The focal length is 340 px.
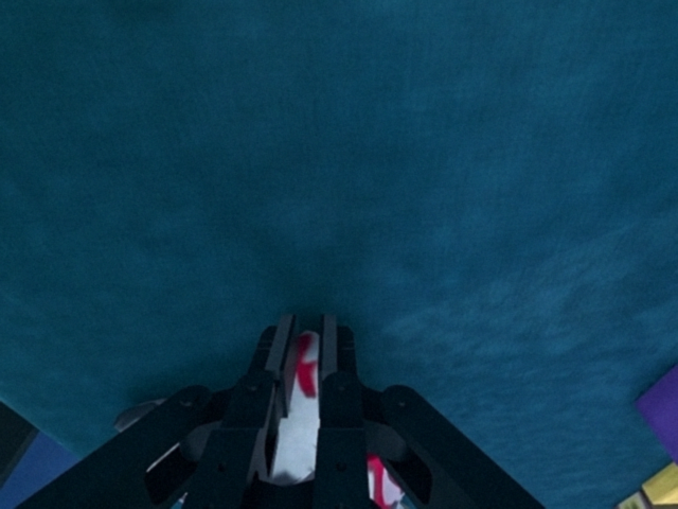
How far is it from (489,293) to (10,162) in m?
0.204

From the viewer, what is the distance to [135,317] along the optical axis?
0.176 m

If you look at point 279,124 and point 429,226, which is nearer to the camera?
point 279,124

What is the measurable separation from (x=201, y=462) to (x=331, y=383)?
4.2 centimetres

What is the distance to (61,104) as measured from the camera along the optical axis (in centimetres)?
11.1

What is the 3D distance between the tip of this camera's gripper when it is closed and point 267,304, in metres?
0.035

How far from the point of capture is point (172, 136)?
0.385ft

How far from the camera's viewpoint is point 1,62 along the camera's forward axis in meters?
0.103

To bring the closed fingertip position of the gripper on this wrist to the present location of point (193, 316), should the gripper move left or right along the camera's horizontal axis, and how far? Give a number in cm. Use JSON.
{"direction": "left", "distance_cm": 6.2}

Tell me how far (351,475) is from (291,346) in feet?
0.201

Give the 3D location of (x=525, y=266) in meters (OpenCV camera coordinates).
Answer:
(0.085, 0.006, 0.154)

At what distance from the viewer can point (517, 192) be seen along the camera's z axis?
0.131 meters

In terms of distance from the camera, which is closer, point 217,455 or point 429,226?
point 217,455

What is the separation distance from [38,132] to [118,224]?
0.040 m

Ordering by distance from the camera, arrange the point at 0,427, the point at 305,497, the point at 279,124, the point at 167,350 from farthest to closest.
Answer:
the point at 0,427 → the point at 167,350 → the point at 279,124 → the point at 305,497

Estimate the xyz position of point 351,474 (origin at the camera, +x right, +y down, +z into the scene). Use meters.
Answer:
(0.003, 0.049, 0.076)

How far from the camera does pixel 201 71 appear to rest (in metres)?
0.105

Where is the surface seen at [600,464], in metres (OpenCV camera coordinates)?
(0.227, 0.183, 0.296)

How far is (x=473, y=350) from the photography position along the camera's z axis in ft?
0.634

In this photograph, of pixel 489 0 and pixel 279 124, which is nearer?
pixel 489 0

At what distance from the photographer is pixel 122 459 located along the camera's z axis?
0.084m

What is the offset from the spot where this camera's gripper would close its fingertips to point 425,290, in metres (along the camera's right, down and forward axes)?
(0.054, -0.020, 0.018)

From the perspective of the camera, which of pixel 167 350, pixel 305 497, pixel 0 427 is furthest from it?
pixel 0 427

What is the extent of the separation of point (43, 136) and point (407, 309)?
0.162 meters

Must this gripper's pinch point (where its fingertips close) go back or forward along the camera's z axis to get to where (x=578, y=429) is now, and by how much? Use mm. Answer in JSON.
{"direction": "forward", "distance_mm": 109}

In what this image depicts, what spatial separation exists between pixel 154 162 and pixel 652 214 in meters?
0.194

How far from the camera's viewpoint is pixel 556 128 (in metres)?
0.116
